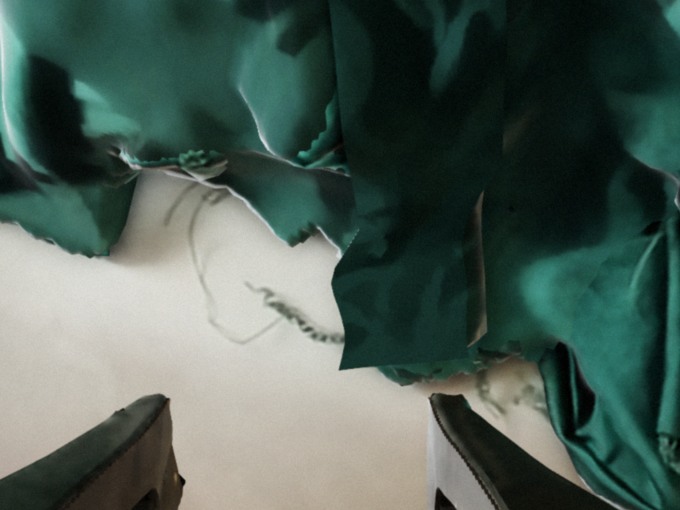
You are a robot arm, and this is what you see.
distance camera to pixel 570,193 ... 7 inches
distance camera to pixel 17,67 ... 7 inches
distance camera to pixel 16,209 ... 8 inches
distance camera to pixel 30,426 ... 9 inches
